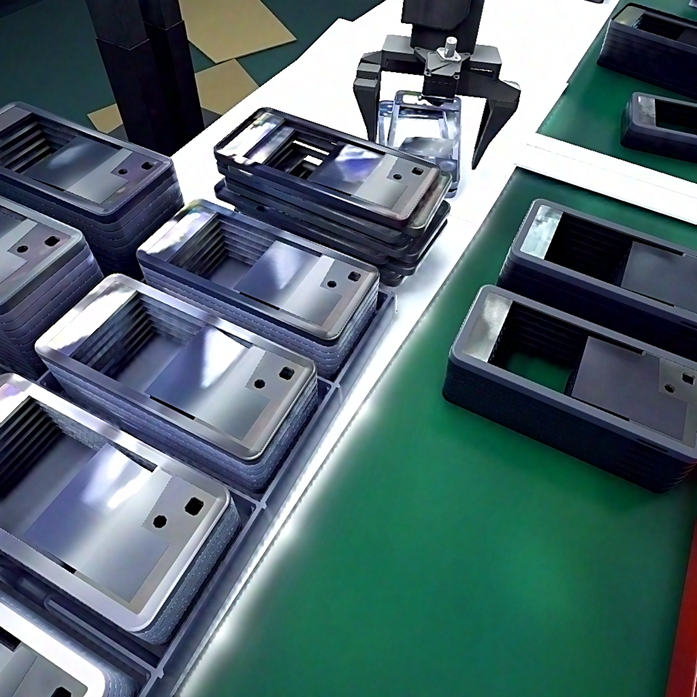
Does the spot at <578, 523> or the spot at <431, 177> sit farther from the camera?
the spot at <431, 177>

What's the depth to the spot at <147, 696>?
25.0 cm

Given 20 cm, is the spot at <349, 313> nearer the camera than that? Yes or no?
no

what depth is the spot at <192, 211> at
40.6 cm

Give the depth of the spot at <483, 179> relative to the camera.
53.5 cm

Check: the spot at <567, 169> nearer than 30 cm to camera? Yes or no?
no

